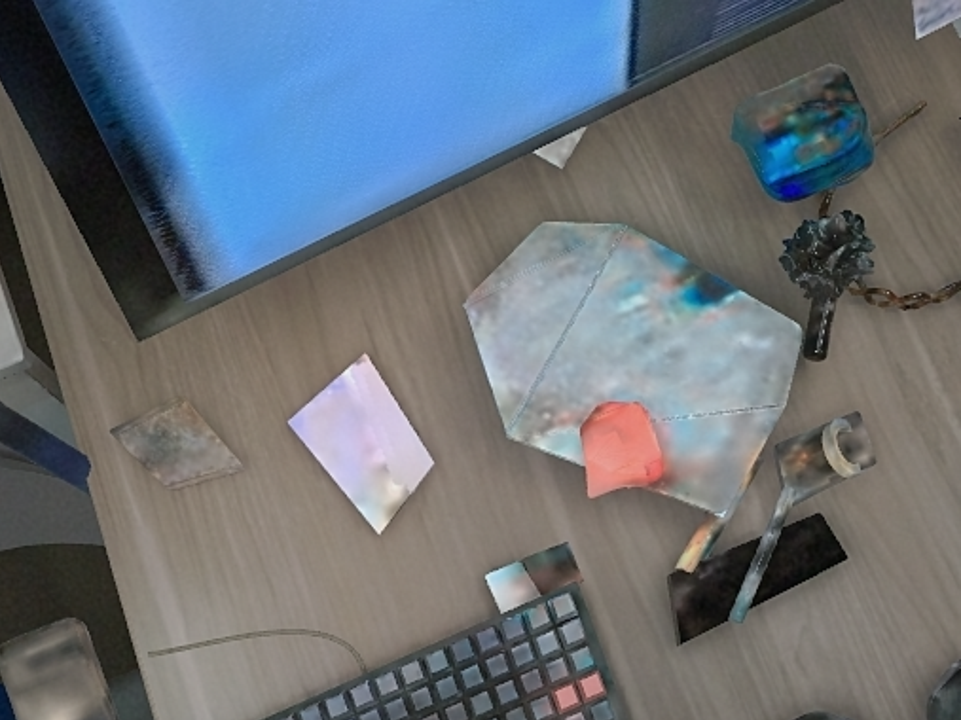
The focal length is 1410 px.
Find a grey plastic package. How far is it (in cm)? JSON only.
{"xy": [535, 338], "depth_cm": 99.1}
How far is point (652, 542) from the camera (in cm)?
99.3
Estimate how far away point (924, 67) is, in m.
1.05
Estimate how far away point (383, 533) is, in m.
1.01
